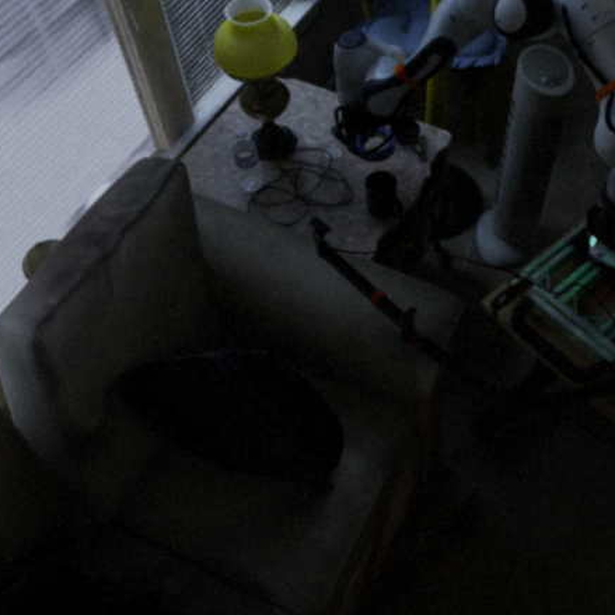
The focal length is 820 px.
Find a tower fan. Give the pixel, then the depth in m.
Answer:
(542, 73), 2.115 m

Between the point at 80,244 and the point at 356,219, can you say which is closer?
the point at 80,244

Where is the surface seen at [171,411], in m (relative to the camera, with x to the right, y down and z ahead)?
(-0.270, 0.207, 1.669)

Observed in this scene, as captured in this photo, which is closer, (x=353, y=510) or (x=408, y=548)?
(x=353, y=510)

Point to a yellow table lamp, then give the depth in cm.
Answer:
(258, 58), 193.7 cm

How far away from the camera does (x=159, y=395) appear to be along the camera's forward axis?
168.5 centimetres

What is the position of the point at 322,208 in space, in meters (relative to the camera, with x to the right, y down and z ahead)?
(0.042, -0.263, 2.150)

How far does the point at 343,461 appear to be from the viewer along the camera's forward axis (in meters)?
1.81

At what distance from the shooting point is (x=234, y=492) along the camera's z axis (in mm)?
1793

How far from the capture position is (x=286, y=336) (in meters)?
1.89

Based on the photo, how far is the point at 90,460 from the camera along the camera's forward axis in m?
1.71

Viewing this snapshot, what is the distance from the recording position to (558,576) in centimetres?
209.9

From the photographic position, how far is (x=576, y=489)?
222.0 centimetres

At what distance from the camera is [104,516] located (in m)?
1.79

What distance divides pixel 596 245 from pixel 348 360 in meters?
0.60

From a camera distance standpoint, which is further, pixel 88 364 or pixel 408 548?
pixel 408 548

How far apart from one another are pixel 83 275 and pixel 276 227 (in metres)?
0.50

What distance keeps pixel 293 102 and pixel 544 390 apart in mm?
1128

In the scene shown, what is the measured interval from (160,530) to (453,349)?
0.75m
